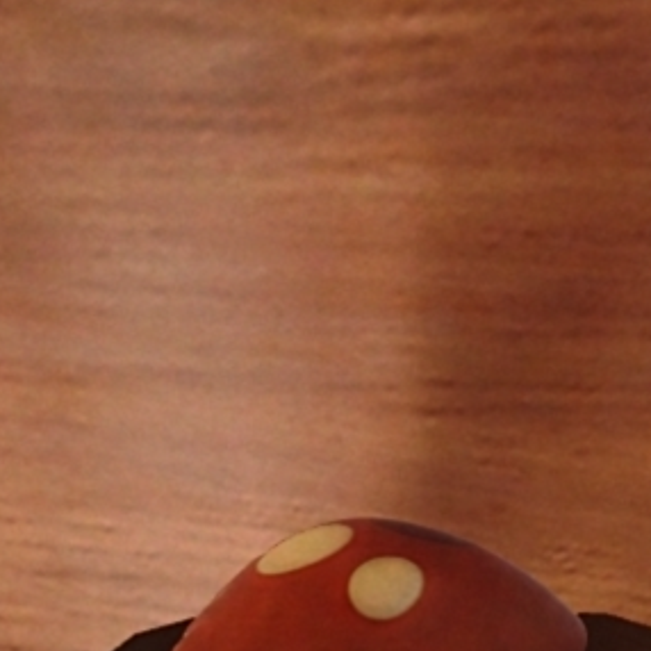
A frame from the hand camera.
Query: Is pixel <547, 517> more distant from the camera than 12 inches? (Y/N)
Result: N
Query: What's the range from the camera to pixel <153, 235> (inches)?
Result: 5.4 inches
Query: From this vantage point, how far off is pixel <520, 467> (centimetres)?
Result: 13.9 centimetres
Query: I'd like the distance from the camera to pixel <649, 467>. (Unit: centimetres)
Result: 13.4 centimetres
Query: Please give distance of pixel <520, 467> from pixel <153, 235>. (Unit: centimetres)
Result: 7.4 centimetres
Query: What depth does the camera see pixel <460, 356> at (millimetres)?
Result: 134 millimetres
